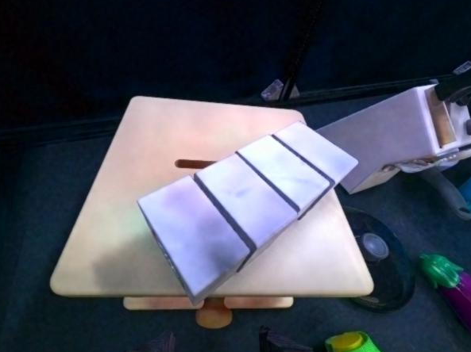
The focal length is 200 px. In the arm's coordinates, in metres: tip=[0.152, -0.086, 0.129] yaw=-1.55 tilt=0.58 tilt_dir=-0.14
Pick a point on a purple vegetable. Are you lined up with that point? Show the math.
Purple vegetable: at (461, 306)
Where the gripper would land: (208, 332)
Gap right in the picture ≈ 0.237 m
Gap up in the picture ≈ 0.018 m
Picture right, in the arm's axes = (cos(yaw), sin(yaw)) = (cos(-1.55), sin(-1.55)) = (0.021, -1.000)
Picture up, in the arm's axes = (-sin(yaw), cos(yaw)) = (1.000, 0.021)
Move = gap right × picture right + gap up × picture up = 0.237 × (0.021, -1.000) + 0.018 × (1.000, 0.021) = (0.023, -0.237) m
Target = tip + move = (0.152, -0.086) + (0.023, -0.237) = (0.175, -0.323) m
Length of the move = √(0.023² + (-0.237)²) = 0.238 m
Lined up (within 0.02 m)? 0.238 ≥ 0.02, so no
